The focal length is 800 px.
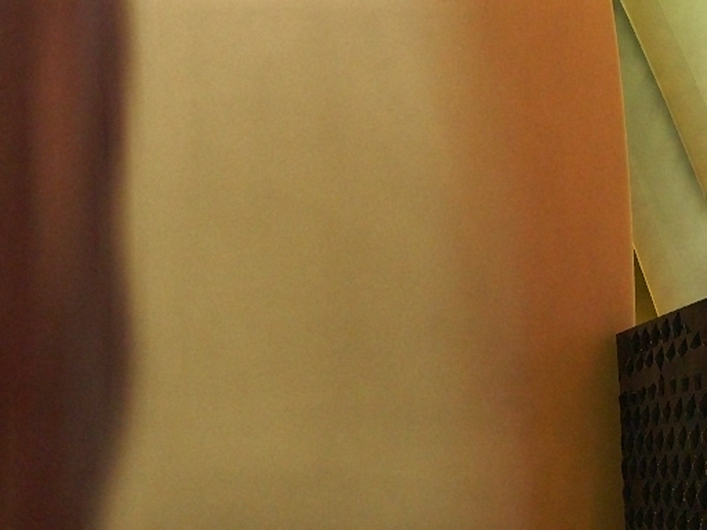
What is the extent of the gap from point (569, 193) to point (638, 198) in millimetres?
68

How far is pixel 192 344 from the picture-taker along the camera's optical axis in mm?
55

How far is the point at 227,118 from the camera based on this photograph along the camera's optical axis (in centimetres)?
5.6

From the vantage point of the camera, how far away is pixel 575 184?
0.06 metres

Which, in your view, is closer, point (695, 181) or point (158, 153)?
point (158, 153)

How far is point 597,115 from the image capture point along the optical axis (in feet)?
0.22

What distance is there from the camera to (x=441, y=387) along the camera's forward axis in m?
0.06

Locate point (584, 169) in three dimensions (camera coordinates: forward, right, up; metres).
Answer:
(0.064, 0.019, 0.008)

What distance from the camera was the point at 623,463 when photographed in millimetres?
63

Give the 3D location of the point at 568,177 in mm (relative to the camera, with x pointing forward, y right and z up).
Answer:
(63, 17, 7)

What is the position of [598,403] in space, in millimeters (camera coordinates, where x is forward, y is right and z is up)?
(61, 19, -11)

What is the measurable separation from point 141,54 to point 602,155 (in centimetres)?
3.7

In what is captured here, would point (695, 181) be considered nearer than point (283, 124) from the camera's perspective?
No

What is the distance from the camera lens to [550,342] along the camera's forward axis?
5.9 cm

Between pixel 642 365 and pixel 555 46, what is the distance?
2.6 cm

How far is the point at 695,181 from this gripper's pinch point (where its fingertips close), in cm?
7.9

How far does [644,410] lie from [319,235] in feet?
0.09

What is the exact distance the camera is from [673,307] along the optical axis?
0.12 m

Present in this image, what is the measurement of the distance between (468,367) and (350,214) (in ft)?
0.05

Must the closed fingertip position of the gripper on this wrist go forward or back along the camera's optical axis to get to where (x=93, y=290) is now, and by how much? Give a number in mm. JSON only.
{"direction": "back", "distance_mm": 22}

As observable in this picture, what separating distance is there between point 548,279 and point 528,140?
0.01 meters

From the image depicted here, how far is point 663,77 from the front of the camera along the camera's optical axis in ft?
0.38

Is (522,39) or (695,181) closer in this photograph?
(522,39)

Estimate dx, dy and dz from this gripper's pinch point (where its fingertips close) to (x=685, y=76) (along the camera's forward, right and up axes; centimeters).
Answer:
(3.6, 5.9, 3.4)
